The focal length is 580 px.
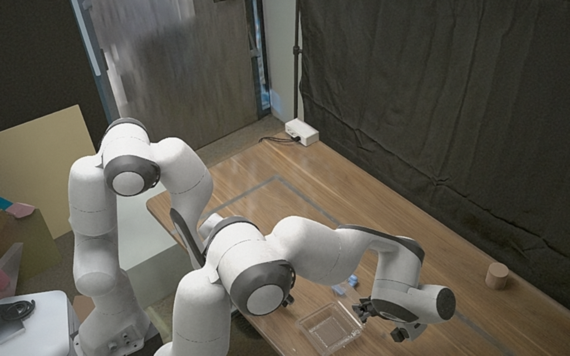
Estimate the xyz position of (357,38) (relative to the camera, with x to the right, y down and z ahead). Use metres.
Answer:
(0.264, -0.511, 2.116)

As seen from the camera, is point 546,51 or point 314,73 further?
point 314,73

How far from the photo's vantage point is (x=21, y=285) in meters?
3.023

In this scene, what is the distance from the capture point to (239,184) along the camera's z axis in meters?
2.207

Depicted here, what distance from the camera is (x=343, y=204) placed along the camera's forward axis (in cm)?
209.2

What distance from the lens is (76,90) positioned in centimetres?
298.9

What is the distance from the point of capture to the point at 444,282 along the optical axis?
1.804 meters

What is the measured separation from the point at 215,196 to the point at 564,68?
123.7 cm

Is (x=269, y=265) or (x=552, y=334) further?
(x=552, y=334)

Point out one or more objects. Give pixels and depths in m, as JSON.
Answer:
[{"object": "white power box", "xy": [304, 133], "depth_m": 2.355}, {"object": "clear plastic container", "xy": [325, 332], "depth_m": 1.689}]

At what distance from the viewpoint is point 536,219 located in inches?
70.95

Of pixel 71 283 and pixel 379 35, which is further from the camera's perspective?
pixel 71 283

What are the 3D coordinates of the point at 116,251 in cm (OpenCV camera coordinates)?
(-43.7, 19.0, 150.0)

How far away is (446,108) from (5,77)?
6.713ft

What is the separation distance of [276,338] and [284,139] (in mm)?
935

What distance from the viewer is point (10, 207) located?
2.828 m

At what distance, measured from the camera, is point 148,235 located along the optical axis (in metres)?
2.815

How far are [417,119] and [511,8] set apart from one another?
1.842 ft
